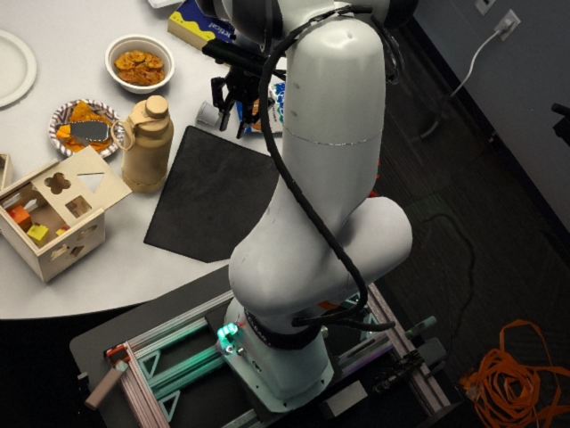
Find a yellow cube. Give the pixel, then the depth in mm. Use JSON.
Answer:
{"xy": [40, 230], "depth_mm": 1101}

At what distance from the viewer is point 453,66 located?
8.640 ft

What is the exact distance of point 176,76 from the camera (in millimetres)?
1393

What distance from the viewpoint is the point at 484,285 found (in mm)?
2271

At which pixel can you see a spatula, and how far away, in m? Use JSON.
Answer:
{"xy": [92, 134], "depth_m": 1.234}

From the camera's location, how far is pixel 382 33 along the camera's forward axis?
23.35 inches

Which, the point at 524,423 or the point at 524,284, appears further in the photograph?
the point at 524,284

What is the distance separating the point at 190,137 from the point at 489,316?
145.7cm

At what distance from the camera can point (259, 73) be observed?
1030mm

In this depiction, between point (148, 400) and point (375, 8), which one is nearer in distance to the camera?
point (375, 8)

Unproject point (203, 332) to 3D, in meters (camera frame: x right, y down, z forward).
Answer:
(-0.147, 0.213, 1.048)

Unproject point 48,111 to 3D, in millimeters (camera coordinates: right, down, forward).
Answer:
(-514, -222, 1262)

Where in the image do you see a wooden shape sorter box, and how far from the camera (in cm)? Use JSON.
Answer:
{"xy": [60, 208], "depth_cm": 104.2}

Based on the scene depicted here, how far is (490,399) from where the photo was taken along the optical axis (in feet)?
6.792

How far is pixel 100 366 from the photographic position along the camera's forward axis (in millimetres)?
977

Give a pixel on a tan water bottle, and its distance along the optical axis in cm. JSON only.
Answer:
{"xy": [138, 168], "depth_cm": 114.2}

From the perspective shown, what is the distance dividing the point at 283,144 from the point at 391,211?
0.191m

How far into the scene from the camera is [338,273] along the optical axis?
2.299ft

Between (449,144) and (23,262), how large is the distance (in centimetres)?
191.8

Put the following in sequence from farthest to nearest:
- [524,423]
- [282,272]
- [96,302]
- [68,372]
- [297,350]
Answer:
[524,423]
[68,372]
[96,302]
[297,350]
[282,272]

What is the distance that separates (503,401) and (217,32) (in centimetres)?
158.8
